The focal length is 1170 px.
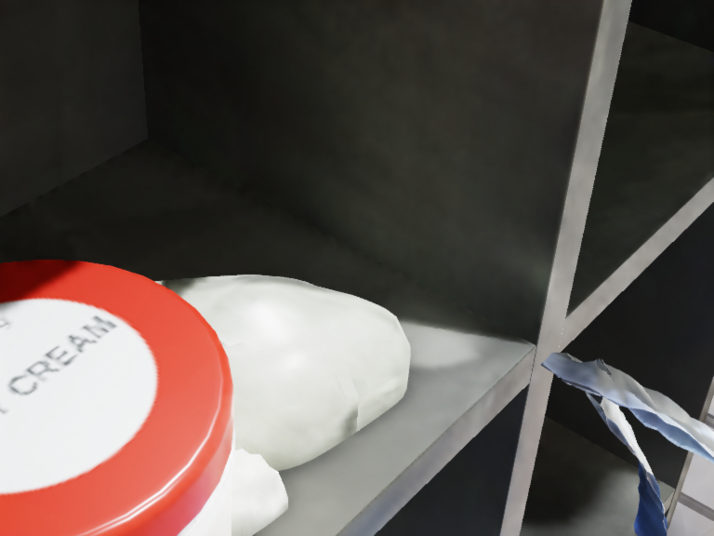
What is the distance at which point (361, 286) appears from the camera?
439mm

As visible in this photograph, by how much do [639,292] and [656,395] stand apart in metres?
0.324

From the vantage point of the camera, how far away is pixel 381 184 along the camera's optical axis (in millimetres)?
430

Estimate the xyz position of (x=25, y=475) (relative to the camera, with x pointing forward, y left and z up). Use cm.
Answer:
(24.2, 6.9, -4.3)

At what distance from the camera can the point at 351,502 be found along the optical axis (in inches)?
14.06

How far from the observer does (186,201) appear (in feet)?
1.559

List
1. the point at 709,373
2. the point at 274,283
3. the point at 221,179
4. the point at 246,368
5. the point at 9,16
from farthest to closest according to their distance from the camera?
the point at 709,373 > the point at 221,179 > the point at 9,16 > the point at 274,283 > the point at 246,368

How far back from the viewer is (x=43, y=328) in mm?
276

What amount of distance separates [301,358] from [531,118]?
105mm

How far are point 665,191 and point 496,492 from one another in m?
0.147

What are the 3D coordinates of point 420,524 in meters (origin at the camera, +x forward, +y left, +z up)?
(0.516, -0.028, -0.113)

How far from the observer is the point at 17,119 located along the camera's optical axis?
1.463 feet

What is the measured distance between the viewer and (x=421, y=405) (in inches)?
15.41

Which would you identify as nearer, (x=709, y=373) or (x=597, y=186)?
(x=597, y=186)

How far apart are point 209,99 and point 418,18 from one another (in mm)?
120

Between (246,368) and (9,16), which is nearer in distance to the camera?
(246,368)

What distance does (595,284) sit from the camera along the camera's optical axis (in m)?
0.447
